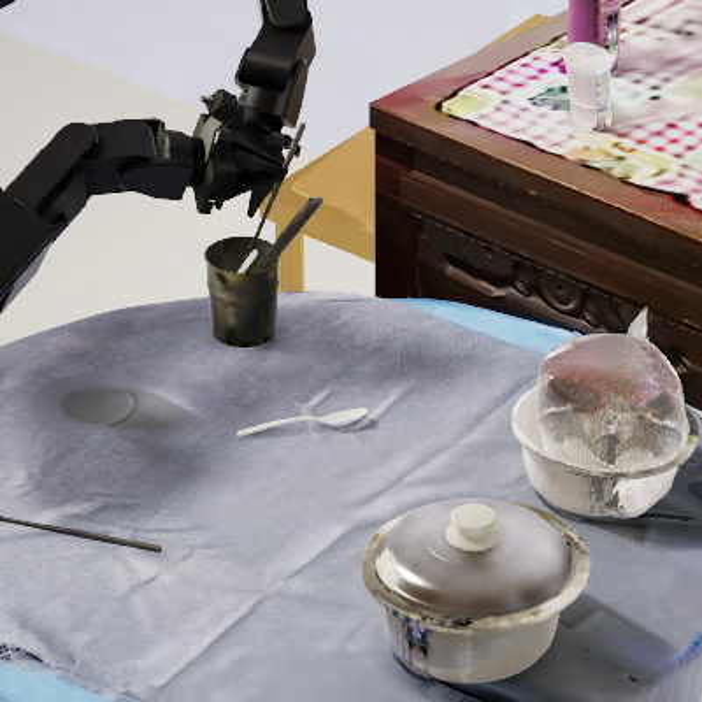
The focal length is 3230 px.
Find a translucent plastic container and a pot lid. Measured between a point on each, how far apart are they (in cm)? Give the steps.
Translucent plastic container: pixel (590, 71), depth ≈ 376.2 cm
Pot lid: pixel (467, 557), depth ≈ 318.8 cm
Difference across the image ≈ 54.4 cm
Depth difference = 376.2 - 318.8 = 57.4 cm
Straight-line distance = √(difference across the image² + depth difference²) = √(54.4² + 57.4²) = 79.1 cm
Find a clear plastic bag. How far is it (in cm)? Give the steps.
Location: (625, 395)
Edges: (542, 433), (677, 376)
Size in pixels = √((677 - 542)² + (433 - 376)²) = 147 px
Actual size ≈ 15.6 cm
Depth = focal length × actual size / size in pixels = 3230 × 15.6 / 147 = 342.8 cm
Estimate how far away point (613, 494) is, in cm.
343.9
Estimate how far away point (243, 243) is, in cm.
378.7
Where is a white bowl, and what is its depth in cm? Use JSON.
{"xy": [571, 490], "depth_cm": 344.6}
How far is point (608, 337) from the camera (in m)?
3.494
